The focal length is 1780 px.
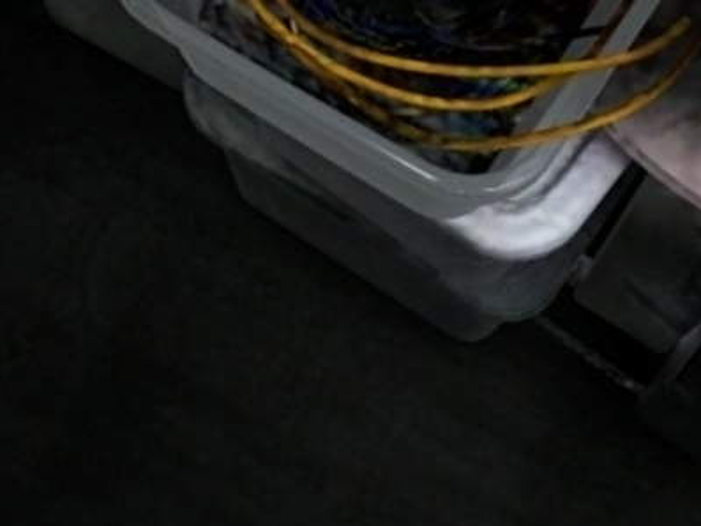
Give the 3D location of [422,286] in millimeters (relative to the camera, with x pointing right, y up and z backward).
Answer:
(57, -19, -1406)

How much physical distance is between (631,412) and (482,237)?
1.809 ft

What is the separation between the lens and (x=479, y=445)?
60.07 inches

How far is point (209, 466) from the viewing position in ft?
4.969

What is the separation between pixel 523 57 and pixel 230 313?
1.922 ft

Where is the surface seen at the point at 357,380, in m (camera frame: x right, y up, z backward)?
(0.006, -0.102, -1.536)

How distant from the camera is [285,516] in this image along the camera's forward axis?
150.7cm

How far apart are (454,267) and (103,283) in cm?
44.0

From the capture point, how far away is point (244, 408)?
1527 mm

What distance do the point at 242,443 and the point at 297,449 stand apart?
47mm

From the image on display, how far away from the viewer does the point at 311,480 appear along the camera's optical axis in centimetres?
151.4

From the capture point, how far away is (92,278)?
5.084ft

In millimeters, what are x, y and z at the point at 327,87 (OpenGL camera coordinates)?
(-13, 100, -1013)

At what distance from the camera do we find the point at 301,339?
5.061 ft

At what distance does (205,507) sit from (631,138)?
2.092 feet

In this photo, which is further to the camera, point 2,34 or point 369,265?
point 2,34

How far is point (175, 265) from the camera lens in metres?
1.555

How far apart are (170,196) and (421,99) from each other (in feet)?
2.348

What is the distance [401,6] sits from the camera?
1026 mm
